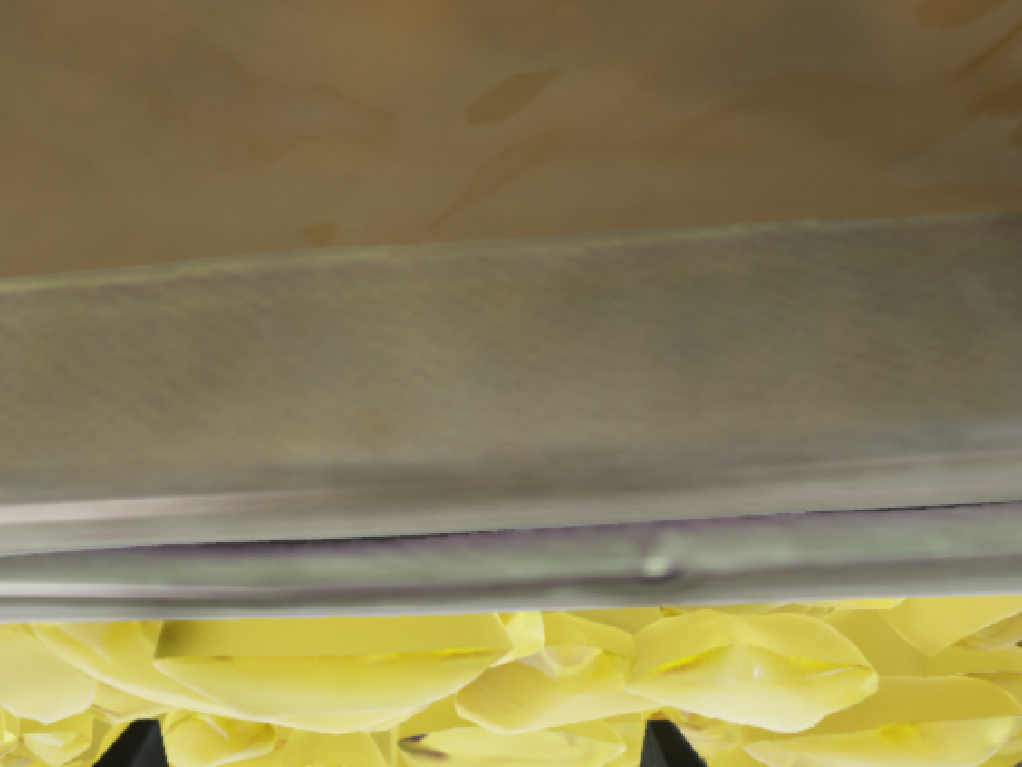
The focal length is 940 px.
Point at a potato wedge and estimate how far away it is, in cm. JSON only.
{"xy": [745, 655], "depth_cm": 15.4}
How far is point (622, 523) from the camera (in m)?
0.084
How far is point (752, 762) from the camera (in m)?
0.214
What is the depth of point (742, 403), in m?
0.081
